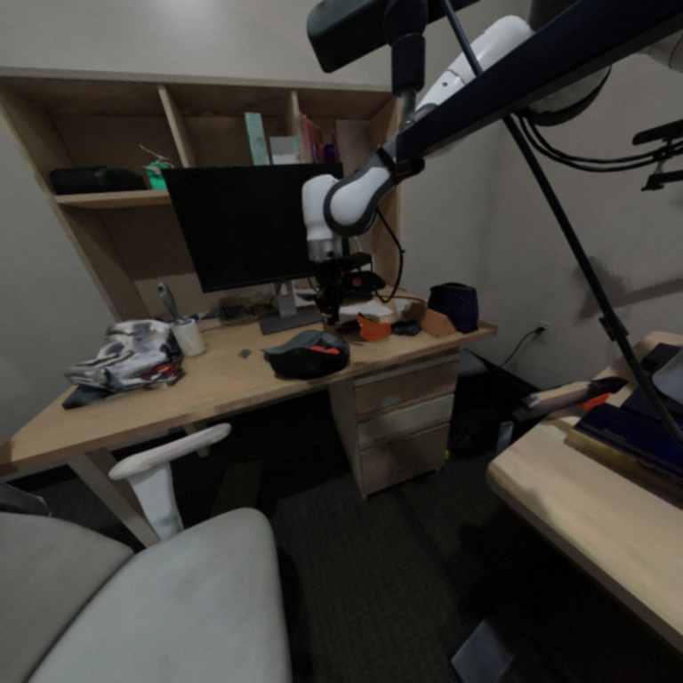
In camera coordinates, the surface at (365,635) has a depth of 69.8 centimetres.
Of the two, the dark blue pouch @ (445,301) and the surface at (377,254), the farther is the surface at (377,254).
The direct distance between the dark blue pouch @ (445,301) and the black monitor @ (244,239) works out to 68.2 centimetres.
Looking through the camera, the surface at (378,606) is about 74.6 centimetres away.
